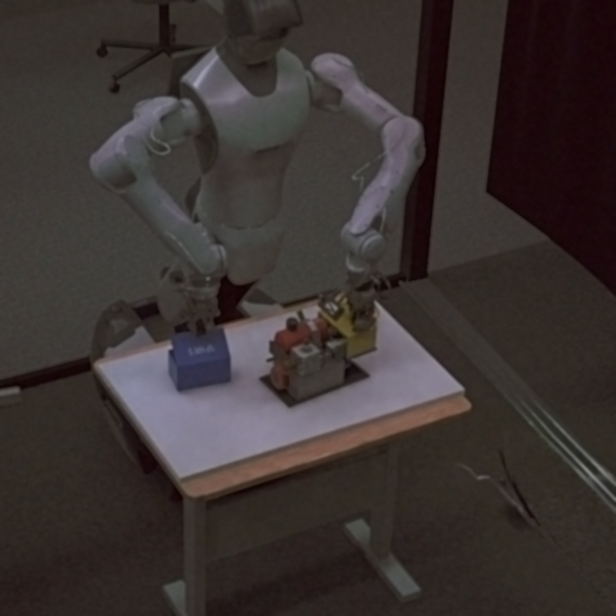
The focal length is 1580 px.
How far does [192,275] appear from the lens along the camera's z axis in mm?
3739

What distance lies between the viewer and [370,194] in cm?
383.2

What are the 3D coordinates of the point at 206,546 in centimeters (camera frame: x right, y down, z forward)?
(-26.1, 61.2, 406.2)

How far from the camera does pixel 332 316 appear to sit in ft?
12.526

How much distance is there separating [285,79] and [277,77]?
23mm

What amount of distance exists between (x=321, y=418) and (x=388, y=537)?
0.635 m

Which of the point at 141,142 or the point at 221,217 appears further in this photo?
the point at 221,217

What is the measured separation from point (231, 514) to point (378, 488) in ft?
1.481

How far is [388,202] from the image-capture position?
3.820 metres

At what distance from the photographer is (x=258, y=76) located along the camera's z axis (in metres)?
3.910

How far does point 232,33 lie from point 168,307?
41.81 inches

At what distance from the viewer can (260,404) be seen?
3.942m

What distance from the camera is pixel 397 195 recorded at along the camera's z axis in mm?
3850

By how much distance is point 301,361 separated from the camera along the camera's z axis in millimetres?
3881

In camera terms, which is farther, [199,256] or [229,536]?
[229,536]

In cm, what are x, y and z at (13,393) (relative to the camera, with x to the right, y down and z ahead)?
(-39.3, 11.4, 211.2)

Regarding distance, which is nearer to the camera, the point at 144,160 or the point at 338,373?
the point at 144,160
